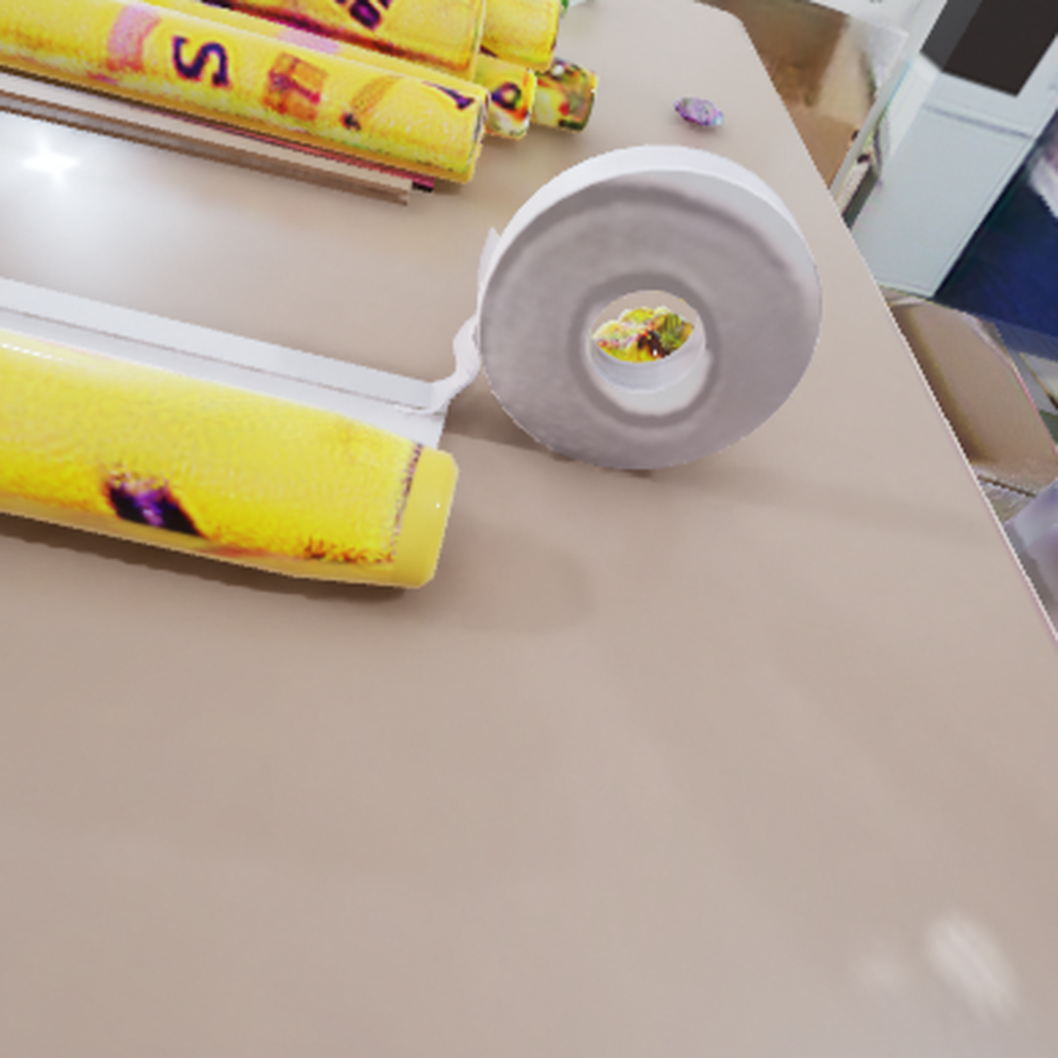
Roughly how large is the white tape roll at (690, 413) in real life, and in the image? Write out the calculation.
Real size ≈ 7.2 cm
Opposite edges: (480, 261), (813, 353)
Apparent size = √((813 - 480)² + (353 - 261)²) = 345 px
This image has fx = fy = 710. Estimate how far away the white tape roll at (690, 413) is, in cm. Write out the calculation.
Distance from the camera = focal length · real size / apparent size = 710 · 7.2 / 345 = 14.8 cm
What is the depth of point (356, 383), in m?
0.17
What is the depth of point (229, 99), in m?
0.23
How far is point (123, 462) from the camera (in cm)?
11.1
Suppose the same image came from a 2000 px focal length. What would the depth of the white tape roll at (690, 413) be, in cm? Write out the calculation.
Distance from the camera = focal length · real size / apparent size = 2000 · 7.2 / 345 = 41.7 cm
